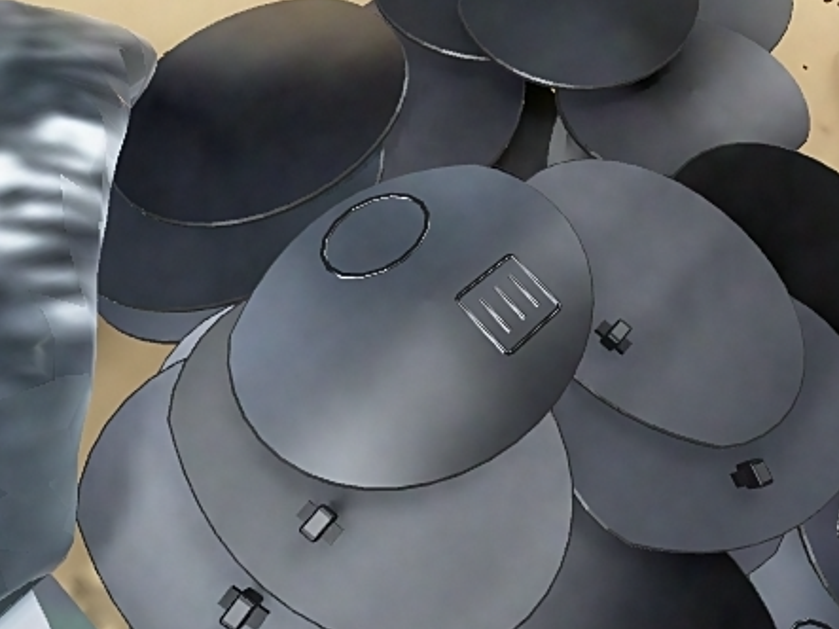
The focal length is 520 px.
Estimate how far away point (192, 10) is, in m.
0.135
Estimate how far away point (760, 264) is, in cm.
11.5
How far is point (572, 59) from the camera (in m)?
0.123
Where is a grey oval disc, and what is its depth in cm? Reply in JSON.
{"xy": [474, 341], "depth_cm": 9.2}
